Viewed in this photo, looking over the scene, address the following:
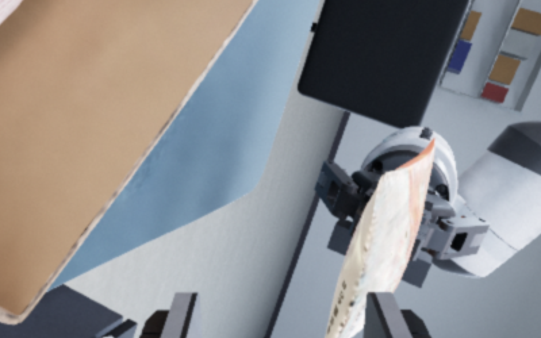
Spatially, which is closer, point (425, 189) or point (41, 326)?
point (425, 189)

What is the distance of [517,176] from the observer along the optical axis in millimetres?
465

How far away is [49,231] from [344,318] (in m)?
0.15

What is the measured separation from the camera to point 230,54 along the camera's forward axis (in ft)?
2.01

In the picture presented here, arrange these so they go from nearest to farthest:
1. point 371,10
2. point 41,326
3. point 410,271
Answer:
point 410,271 → point 41,326 → point 371,10

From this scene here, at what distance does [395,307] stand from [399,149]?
0.931 feet

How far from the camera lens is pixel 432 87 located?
1479 mm

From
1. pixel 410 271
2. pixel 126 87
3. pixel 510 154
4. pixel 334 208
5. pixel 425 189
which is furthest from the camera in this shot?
pixel 510 154

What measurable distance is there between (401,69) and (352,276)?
1346mm

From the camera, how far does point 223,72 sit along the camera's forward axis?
0.61 m

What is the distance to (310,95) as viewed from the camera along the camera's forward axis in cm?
160.6

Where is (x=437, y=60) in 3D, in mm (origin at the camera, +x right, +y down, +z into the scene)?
(494, -322, 1458)

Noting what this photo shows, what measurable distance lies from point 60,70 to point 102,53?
23 mm

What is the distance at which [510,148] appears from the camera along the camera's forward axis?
475 millimetres

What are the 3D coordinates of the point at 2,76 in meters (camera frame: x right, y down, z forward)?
(-0.141, -0.049, 0.256)

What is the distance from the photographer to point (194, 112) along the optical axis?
58.0cm

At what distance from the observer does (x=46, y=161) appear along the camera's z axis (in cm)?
22.4

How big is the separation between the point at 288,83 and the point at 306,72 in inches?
28.83

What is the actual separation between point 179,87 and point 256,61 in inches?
18.63

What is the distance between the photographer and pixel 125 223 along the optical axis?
0.53m

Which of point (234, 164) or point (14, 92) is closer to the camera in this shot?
point (14, 92)

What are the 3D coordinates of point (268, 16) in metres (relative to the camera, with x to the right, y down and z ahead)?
(-0.003, -0.211, 0.682)
